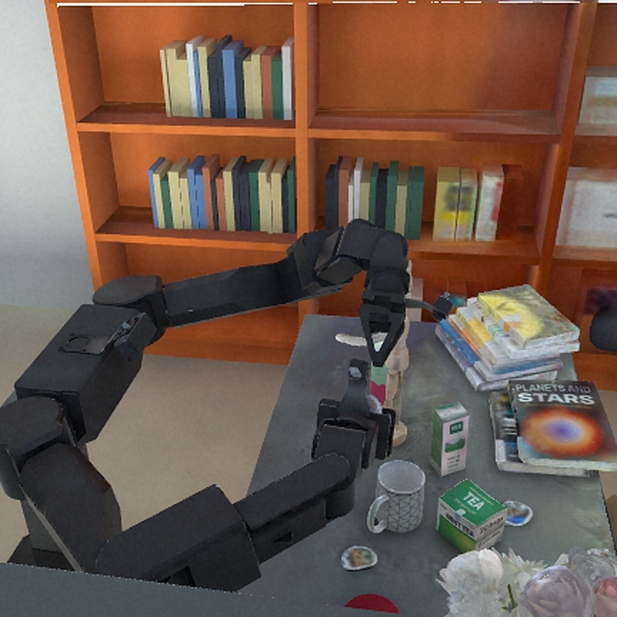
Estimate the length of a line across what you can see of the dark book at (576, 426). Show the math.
Actual size ≈ 17.3 cm
Endpoints: (515, 426), (611, 426)
Size in the image = 611 - 515 = 96 px
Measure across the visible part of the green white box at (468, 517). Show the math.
Actual size ≈ 12.2 cm
Endpoints: (440, 497), (499, 541)
Size in the image = √((499 - 440)² + (541 - 497)²) = 74 px
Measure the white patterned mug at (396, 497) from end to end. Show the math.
Actual size ≈ 11.6 cm
Endpoints: (393, 530), (400, 460)
Size in the image = √((400 - 393)² + (530 - 460)²) = 70 px
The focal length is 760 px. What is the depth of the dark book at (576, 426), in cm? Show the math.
Depth = focal length · actual size / size in the image = 760 · 17.3 / 96 = 137.0 cm
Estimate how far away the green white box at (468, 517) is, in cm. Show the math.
Depth = focal length · actual size / size in the image = 760 · 12.2 / 74 = 125.3 cm
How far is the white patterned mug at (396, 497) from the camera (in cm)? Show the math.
Depth = focal length · actual size / size in the image = 760 · 11.6 / 70 = 125.9 cm
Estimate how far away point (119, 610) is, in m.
0.652
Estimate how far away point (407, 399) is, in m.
1.580
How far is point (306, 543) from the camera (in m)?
1.256
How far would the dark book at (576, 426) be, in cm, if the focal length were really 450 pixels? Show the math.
Depth = focal length · actual size / size in the image = 450 · 17.3 / 96 = 81.1 cm
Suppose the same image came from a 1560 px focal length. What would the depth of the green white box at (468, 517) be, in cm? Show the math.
Depth = focal length · actual size / size in the image = 1560 · 12.2 / 74 = 257.2 cm
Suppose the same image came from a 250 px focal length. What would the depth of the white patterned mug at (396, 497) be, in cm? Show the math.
Depth = focal length · actual size / size in the image = 250 · 11.6 / 70 = 41.4 cm
